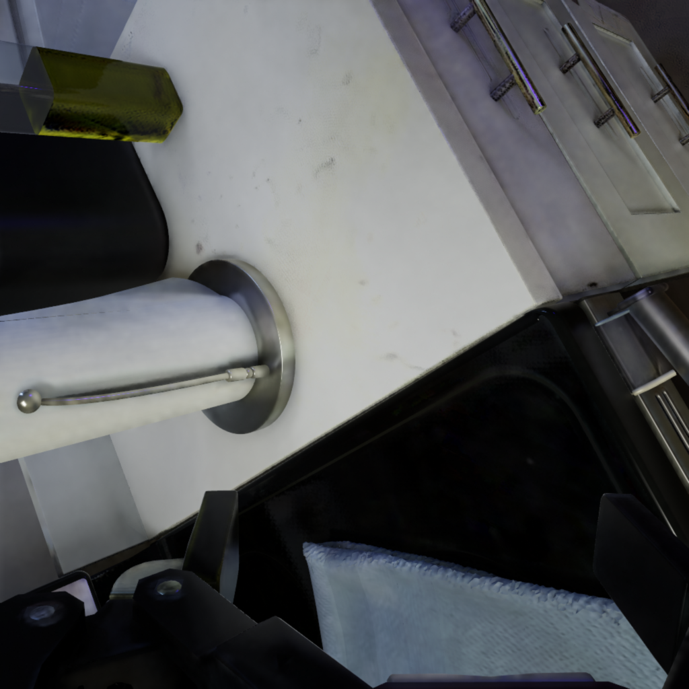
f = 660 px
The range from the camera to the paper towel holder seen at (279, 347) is 57.4 cm.
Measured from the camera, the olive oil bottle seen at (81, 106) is 57.4 cm away.
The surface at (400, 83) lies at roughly 46.4 cm from the camera.
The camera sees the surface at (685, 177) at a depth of 84.3 cm.
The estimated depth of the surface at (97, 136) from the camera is 62.0 cm.
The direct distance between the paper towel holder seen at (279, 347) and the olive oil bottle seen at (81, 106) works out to 27.4 cm.
